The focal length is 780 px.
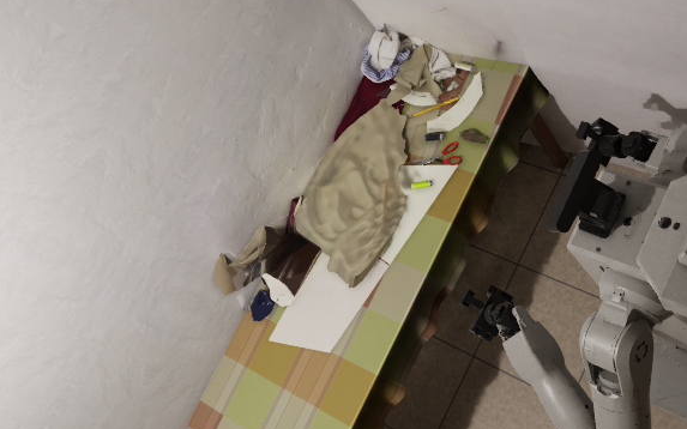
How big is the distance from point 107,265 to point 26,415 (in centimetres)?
45.6

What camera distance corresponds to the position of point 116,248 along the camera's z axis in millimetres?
2157

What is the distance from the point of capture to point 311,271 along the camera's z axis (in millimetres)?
2601

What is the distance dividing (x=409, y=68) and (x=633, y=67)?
749 mm

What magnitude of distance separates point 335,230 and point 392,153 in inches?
12.52

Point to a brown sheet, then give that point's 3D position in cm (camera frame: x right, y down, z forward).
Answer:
(271, 251), at (-24.1, 12.3, 260.5)

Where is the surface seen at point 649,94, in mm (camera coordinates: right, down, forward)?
(890, -351, 2257)

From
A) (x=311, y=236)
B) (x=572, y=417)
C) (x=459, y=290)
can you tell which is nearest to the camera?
(x=572, y=417)

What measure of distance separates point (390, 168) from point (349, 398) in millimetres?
747

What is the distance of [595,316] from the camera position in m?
1.57

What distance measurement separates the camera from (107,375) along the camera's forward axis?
228.8 centimetres

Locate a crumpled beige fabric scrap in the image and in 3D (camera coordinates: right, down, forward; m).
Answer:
[419,62], at (0.256, -0.514, 2.631)

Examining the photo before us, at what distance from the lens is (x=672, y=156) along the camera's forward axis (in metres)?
1.60

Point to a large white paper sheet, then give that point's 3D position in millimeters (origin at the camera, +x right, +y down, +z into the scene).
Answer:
(297, 325), at (-150, 365, 2557)

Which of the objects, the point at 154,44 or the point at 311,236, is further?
the point at 311,236

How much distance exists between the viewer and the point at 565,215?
4.838 ft

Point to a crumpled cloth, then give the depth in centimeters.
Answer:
[384,50], 259.5 centimeters

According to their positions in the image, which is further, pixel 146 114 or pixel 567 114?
pixel 567 114

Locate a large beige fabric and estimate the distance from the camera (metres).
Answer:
(366,203), 2.576 metres

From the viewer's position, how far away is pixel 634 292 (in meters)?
1.52

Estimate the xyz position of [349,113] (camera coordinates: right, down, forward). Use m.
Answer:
(0.021, -0.356, 2.724)

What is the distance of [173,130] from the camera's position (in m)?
2.17
